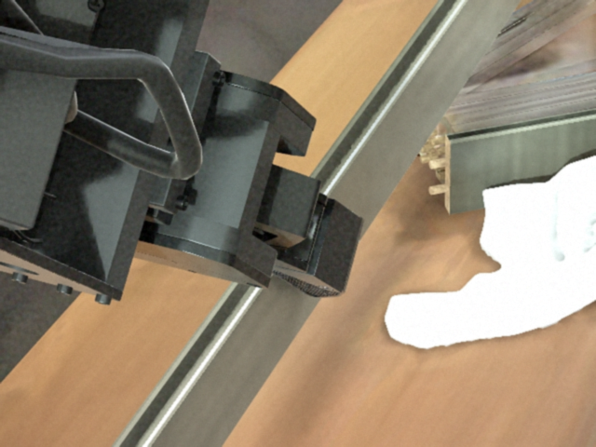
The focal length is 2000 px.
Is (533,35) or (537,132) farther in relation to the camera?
(533,35)

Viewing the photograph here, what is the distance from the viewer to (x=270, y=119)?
57.0 cm

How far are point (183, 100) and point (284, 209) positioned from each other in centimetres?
12.1

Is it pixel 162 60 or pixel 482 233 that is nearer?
pixel 162 60

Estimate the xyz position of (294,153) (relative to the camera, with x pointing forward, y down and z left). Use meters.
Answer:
(0.601, -0.021, 0.001)

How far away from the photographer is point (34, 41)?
17.90 inches

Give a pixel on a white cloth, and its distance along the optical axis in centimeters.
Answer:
(561, 229), 134.1 centimeters

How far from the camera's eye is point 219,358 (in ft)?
2.176

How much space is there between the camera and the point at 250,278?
58.3 centimetres

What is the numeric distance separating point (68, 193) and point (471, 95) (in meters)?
0.894

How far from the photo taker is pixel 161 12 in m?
0.545

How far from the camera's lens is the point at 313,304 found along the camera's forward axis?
739 millimetres

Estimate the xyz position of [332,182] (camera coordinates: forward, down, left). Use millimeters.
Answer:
(733, -15, -13)

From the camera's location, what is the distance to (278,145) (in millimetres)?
596

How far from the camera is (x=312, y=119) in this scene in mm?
598

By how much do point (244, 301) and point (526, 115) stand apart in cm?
73.8

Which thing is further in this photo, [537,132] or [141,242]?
[537,132]

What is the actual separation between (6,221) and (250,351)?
0.749 ft
